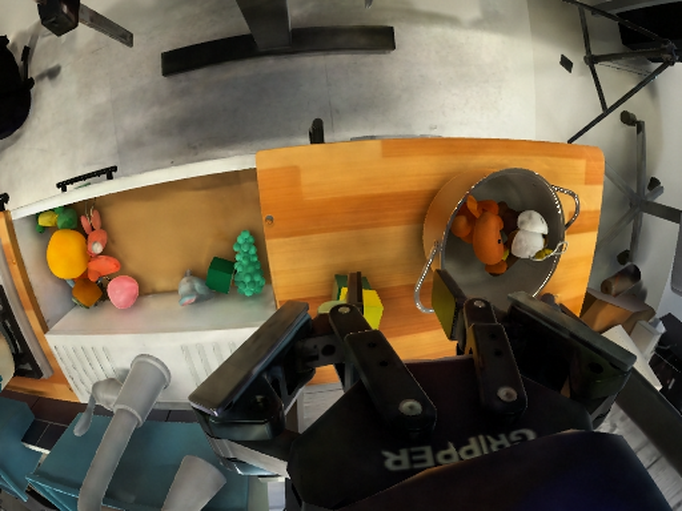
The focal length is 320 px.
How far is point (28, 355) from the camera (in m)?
0.253
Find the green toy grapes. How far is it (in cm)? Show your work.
Location: (245, 265)
Endpoints: (247, 231), (250, 296)
Span in the image = √((250 - 247)² + (296 - 231)²) = 65 px
Real span ≈ 7.4 cm
Depth = focal length · real span / span in the image = 320 · 7.4 / 65 = 36.4 cm
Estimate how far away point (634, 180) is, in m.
0.944
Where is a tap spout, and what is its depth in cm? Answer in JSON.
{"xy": [120, 431], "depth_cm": 20.5}
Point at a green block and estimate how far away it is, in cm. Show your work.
Location: (215, 276)
Endpoints: (215, 291), (223, 259)
Span in the image = √((223 - 215)² + (291 - 259)²) = 33 px
Real span ≈ 3.9 cm
Depth = focal length · real span / span in the image = 320 · 3.9 / 33 = 37.8 cm
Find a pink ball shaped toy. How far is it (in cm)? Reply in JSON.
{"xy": [123, 290], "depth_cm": 32.3}
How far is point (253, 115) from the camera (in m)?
0.736
